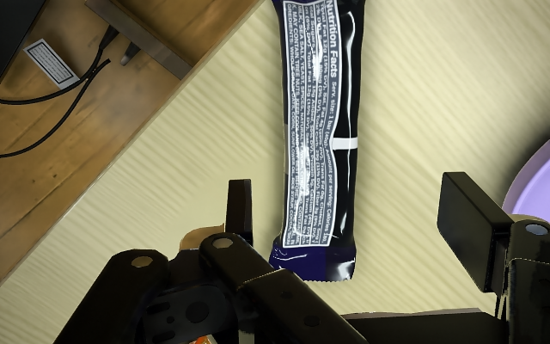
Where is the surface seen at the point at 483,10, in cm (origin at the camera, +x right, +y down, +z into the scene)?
(10.1, -7.8, 24.9)

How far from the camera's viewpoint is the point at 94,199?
27.5 cm

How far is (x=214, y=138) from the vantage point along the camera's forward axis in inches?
10.49

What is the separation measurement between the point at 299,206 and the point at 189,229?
0.065m

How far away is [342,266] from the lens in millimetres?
278

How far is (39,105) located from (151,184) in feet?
2.639

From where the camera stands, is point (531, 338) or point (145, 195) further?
point (145, 195)

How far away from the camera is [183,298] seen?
117 mm

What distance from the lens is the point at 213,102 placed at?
259 millimetres

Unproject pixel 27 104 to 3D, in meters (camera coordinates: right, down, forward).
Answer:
(-0.464, -0.127, 0.970)

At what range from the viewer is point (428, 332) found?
9.8 cm

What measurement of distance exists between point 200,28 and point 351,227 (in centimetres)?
74.3

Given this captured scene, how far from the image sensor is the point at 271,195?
0.919 feet

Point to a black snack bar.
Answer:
(311, 55)

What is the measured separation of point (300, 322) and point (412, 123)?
199mm

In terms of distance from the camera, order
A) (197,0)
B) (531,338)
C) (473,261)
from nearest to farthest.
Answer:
(531,338) < (473,261) < (197,0)

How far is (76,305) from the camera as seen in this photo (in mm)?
300

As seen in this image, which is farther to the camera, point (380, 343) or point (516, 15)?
point (516, 15)
